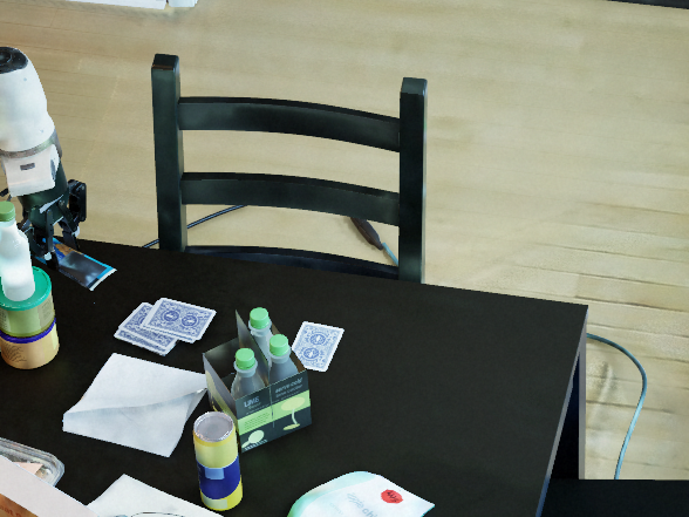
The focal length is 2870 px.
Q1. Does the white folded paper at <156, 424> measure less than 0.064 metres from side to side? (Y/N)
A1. N

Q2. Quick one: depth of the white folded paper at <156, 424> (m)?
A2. 4.04 metres

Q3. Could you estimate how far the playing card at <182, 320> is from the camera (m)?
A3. 4.18 metres

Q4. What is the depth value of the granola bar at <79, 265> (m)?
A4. 4.16 metres

